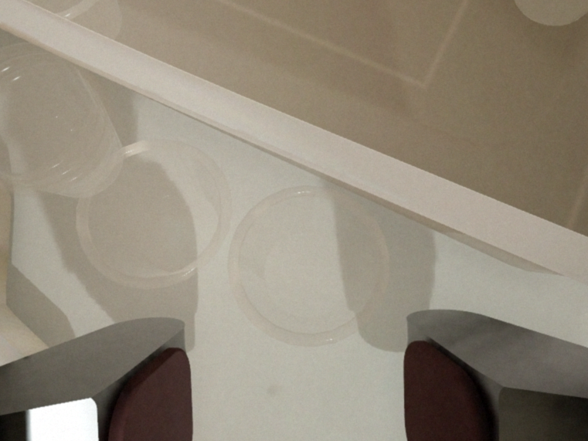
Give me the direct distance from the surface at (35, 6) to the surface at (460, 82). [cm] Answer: 14.0 cm
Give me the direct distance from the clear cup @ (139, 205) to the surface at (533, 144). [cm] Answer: 14.5 cm
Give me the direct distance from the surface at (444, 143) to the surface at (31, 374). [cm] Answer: 14.2 cm
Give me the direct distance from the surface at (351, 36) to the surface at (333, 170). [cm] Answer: 10.3 cm
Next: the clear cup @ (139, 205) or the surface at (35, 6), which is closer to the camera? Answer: the surface at (35, 6)
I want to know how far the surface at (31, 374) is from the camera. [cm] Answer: 7.4 cm
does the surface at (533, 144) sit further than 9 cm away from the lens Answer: yes
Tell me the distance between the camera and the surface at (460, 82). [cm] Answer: 15.9 cm
